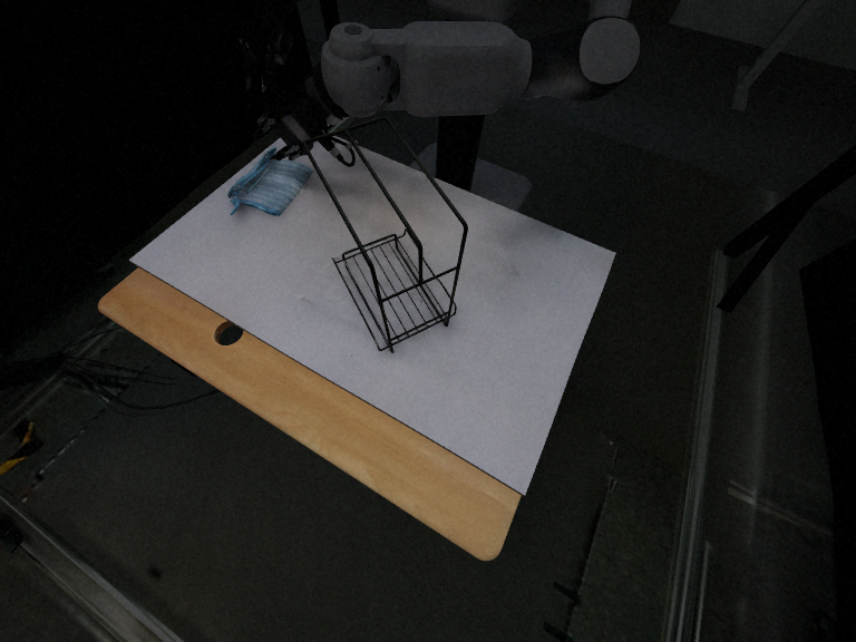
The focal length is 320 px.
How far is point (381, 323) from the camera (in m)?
0.56
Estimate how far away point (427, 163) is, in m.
1.29
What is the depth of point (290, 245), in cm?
62.7
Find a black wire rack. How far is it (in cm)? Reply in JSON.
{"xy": [352, 232], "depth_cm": 31.3}
